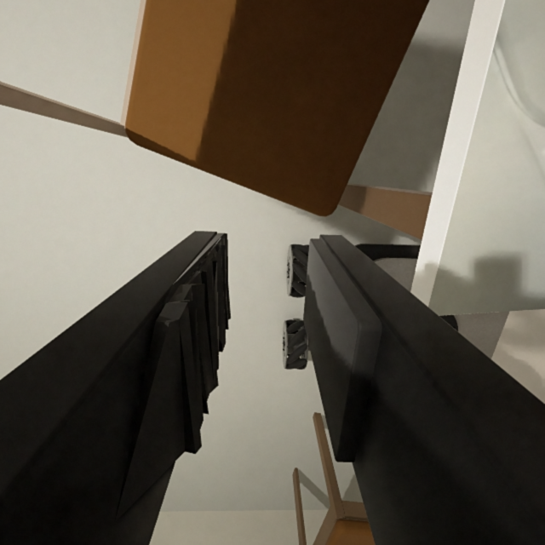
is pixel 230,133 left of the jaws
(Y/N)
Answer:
Y
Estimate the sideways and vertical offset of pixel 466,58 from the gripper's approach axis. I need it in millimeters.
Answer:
It's 151 mm right and 109 mm up in the gripper's frame.
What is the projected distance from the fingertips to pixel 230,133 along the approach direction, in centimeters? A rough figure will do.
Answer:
That'd be 43 cm.
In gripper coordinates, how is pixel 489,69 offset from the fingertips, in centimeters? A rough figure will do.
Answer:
The TCP reaches pixel 489,69 after a tool-frame translation of 15 cm right, 9 cm up and 15 cm forward.
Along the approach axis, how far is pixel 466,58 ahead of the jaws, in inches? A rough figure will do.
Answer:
Something like 7 in.
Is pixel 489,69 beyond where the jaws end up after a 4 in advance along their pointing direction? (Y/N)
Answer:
Y
